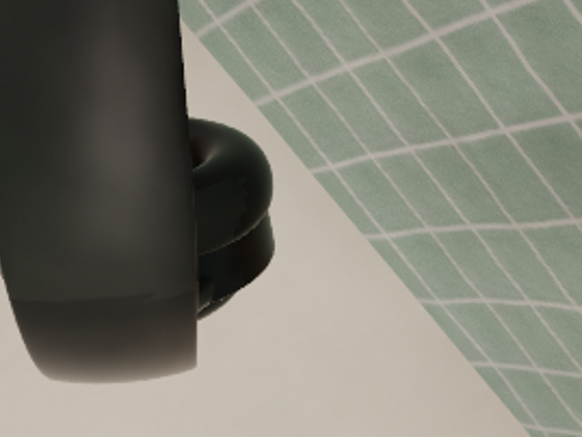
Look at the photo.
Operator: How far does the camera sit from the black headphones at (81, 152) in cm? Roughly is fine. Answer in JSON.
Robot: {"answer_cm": 14}
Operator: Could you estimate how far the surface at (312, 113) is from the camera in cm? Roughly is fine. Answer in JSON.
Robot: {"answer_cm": 58}
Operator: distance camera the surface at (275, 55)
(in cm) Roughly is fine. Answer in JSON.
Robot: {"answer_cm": 56}
